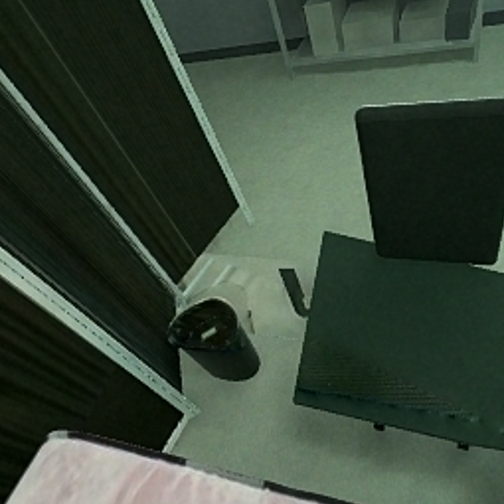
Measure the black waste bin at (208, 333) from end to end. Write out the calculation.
True size ≈ 33.6 cm
Opposite edges: (183, 308), (258, 369)
Apparent size = √((258 − 183)² + (369 − 308)²) = 97 px
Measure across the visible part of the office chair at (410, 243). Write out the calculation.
True size ≈ 63.5 cm
Opposite edges: (401, 103), (423, 434)
Apparent size = √((423 − 401)² + (434 − 103)²) = 332 px
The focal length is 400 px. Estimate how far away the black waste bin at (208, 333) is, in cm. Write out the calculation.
Depth = focal length × true size / apparent size = 400 × 33.6 / 97 = 138.6 cm
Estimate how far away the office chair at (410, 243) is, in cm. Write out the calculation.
Depth = focal length × true size / apparent size = 400 × 63.5 / 332 = 76.5 cm
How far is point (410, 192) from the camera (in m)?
0.87
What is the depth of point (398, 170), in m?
0.84
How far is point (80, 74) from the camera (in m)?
1.16
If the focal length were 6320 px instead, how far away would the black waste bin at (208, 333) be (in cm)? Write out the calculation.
Depth = focal length × true size / apparent size = 6320 × 33.6 / 97 = 2189.2 cm
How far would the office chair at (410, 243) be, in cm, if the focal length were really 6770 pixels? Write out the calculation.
Depth = focal length × true size / apparent size = 6770 × 63.5 / 332 = 1294.9 cm
